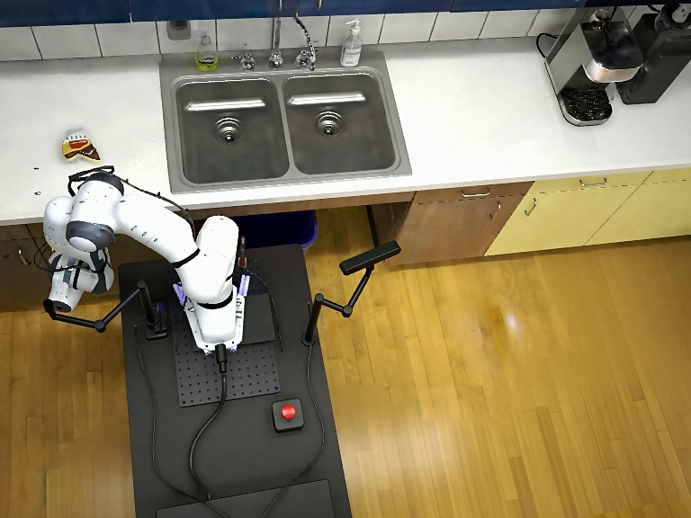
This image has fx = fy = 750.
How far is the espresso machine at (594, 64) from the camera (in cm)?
287.5
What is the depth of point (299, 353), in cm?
235.7
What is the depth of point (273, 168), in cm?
270.6
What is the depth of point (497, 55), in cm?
291.2
